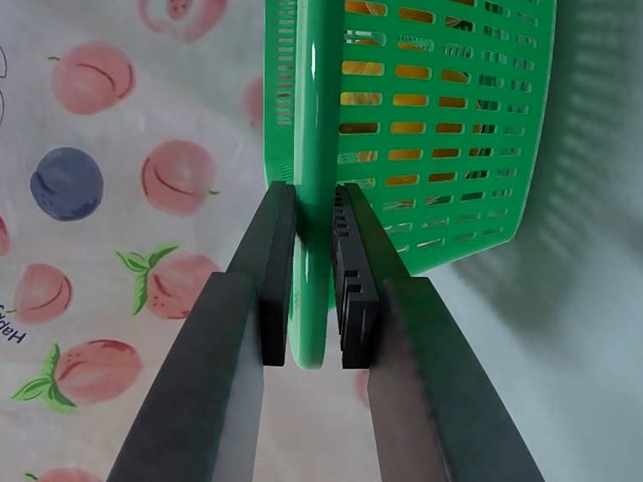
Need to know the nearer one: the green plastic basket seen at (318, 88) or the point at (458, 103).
the green plastic basket seen at (318, 88)

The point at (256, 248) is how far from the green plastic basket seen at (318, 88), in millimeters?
34 millimetres

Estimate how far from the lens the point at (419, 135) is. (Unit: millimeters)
101 millimetres

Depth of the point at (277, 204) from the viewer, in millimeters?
78 millimetres

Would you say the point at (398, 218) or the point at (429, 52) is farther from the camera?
the point at (398, 218)

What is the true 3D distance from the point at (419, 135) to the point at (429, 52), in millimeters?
24 millimetres

